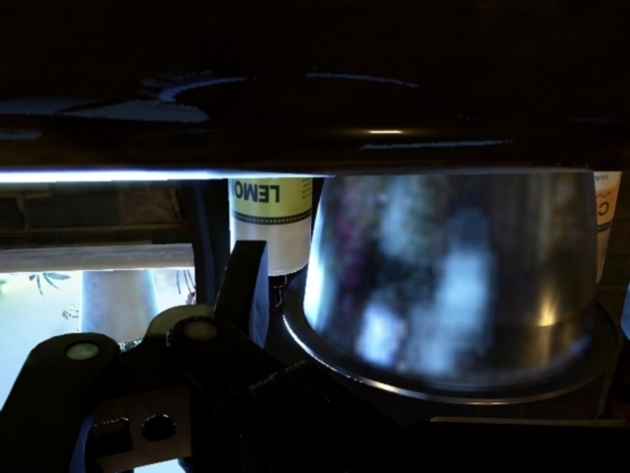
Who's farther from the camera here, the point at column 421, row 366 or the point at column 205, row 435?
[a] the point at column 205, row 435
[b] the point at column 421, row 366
b
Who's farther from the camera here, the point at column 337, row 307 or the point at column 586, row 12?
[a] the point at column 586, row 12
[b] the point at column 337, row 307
b
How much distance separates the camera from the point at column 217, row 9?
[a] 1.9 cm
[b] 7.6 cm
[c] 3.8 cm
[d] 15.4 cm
b
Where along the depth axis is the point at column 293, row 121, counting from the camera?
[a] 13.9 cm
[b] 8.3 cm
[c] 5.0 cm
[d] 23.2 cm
b
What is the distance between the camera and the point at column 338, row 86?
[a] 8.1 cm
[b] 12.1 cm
a
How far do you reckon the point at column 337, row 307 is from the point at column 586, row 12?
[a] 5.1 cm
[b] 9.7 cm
b
